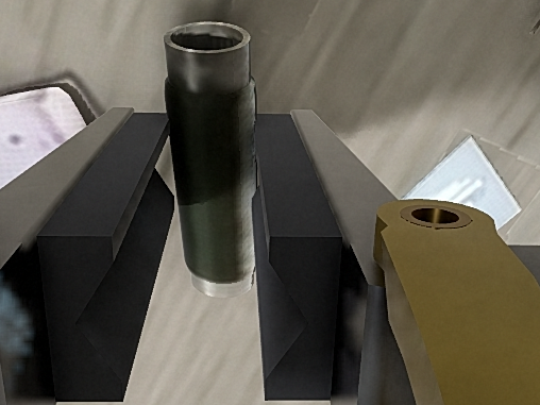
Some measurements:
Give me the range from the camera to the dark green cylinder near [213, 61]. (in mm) About 111 mm from the camera.
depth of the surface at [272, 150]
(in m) It's roughly 0.100 m from the lens.
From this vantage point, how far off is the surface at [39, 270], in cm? About 6.5 cm.
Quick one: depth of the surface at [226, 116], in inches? Depth: 4.6 in.
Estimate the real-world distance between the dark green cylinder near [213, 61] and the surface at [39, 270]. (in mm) That's roughly 57 mm.
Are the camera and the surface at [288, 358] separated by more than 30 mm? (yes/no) Yes.
